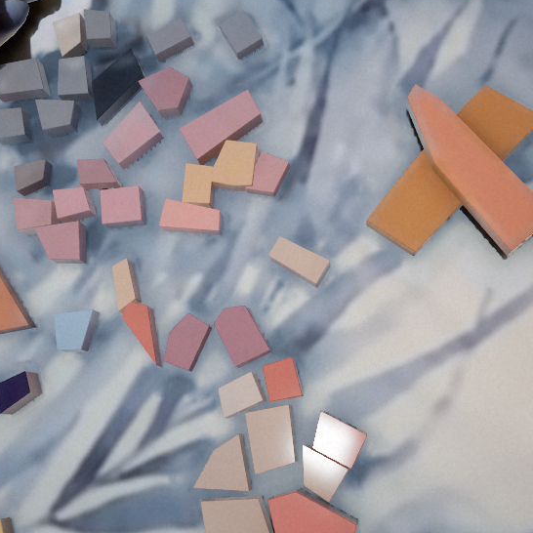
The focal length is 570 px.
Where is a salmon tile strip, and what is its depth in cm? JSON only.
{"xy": [500, 207], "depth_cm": 15.2}
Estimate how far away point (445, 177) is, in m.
0.158
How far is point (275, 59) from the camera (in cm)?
19.4
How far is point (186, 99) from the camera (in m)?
0.195
